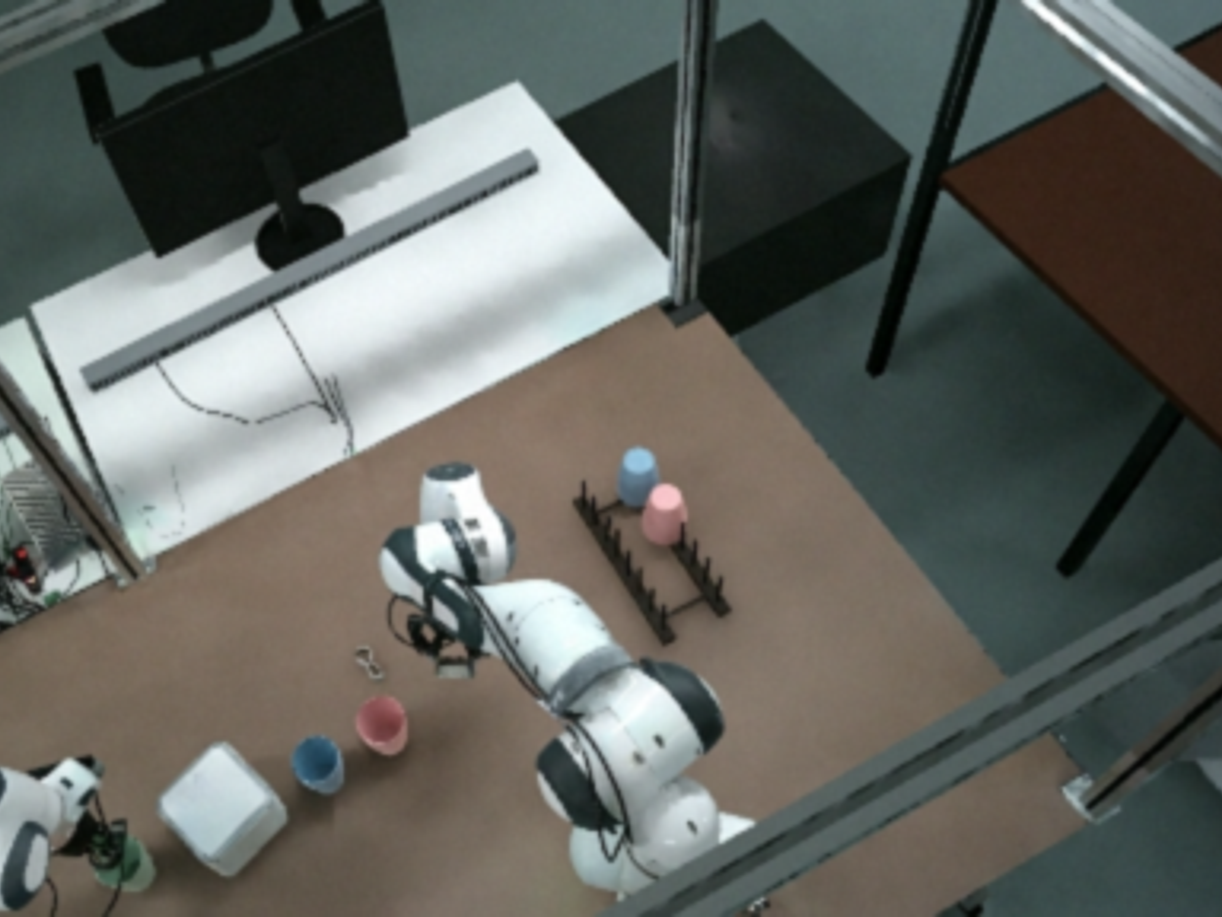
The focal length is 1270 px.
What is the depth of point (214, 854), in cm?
197.1
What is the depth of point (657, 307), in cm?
255.2
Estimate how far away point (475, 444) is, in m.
2.440
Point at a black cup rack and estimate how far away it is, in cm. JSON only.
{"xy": [704, 584], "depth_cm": 221.2}
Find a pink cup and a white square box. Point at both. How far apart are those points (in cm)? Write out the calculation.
Pink cup: at (673, 511), depth ~ 218.3 cm
White square box: at (198, 807), depth ~ 201.3 cm
Difference across the image ~ 91.2 cm
Depth difference = 218.3 - 201.3 = 17.0 cm
Distance = sqrt(difference across the image**2 + depth difference**2) = sqrt(91.2**2 + 17.0**2) = 92.8 cm
